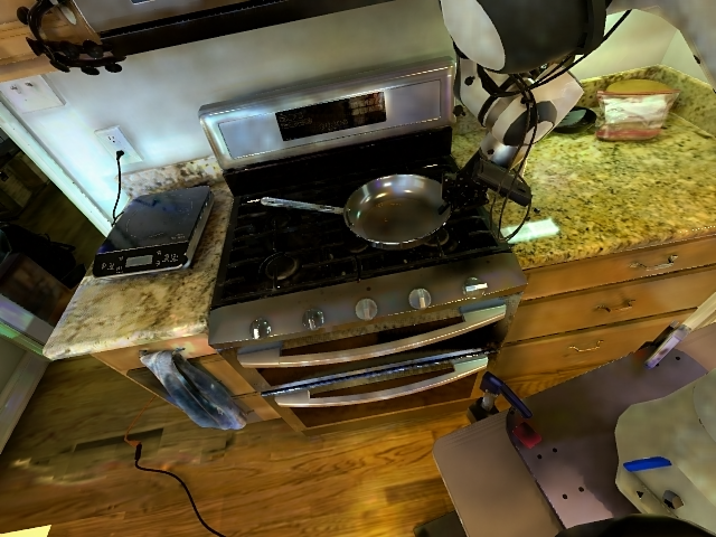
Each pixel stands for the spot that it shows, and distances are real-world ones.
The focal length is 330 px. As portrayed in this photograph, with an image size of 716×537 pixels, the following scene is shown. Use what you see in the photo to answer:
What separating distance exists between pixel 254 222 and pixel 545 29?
3.236 ft

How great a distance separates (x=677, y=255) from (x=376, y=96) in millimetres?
920

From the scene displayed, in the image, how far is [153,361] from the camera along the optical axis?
2.876 ft

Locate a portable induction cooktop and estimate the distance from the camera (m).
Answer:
(152, 239), 0.934 m

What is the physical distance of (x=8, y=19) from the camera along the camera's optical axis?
0.606 meters

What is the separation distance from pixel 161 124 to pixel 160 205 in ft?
0.889

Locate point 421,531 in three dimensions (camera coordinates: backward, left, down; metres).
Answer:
(-1.127, -0.217, 0.903)

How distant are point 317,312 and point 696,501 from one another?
0.624 meters

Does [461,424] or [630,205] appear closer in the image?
[630,205]

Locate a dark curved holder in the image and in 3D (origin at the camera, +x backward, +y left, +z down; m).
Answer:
(40, 43), at (-0.588, 0.568, -0.404)

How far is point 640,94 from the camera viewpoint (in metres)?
1.011

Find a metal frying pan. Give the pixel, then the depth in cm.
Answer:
(380, 205), 90.6 cm

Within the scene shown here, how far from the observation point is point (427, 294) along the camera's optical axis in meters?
0.752

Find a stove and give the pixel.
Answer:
(225, 260)

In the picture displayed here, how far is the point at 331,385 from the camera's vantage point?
1.030 metres

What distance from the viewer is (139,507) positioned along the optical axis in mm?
1361

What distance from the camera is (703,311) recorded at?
1174 millimetres

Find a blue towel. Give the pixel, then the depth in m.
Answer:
[226, 411], 1.090 m

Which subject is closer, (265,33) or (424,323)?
(424,323)

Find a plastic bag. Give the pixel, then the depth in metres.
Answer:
(639, 125), 1.010 metres

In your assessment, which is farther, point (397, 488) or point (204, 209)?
point (397, 488)

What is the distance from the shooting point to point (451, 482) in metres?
0.481

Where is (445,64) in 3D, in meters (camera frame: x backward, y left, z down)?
(-0.919, -0.246, -0.571)
